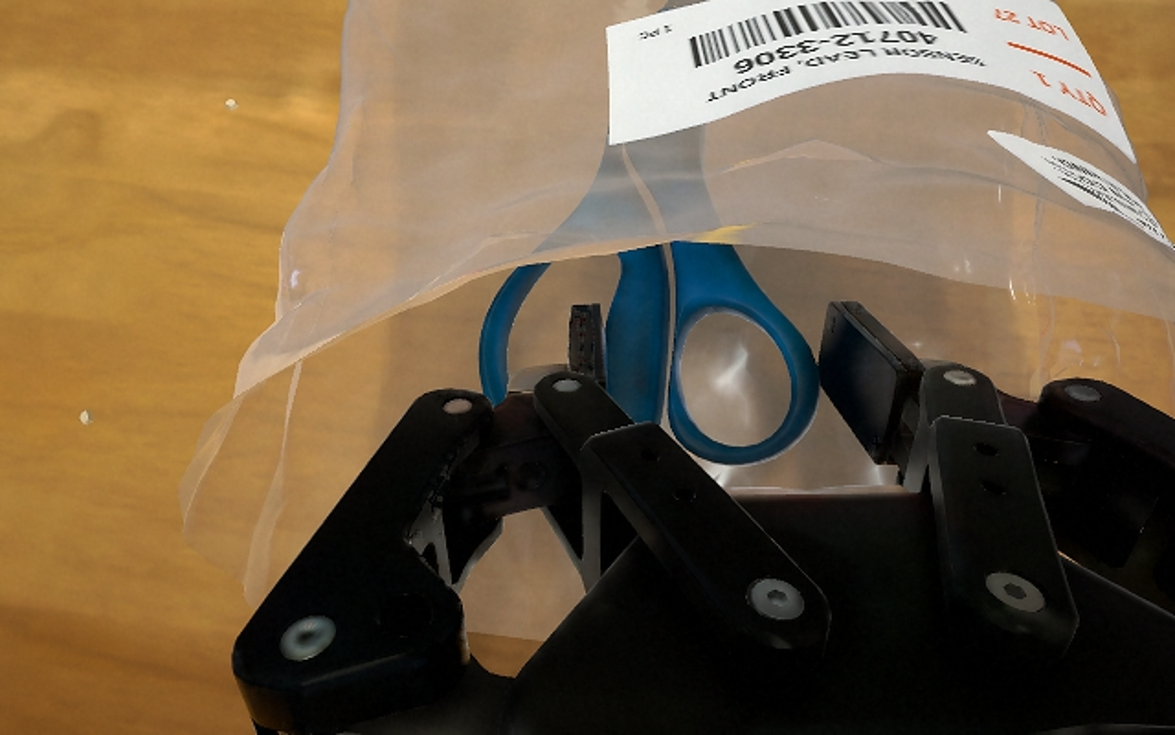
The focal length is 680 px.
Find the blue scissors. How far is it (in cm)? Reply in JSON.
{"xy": [724, 287], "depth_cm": 16.6}
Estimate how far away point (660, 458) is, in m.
0.09
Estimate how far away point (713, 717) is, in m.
0.07
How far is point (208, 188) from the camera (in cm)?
21.3
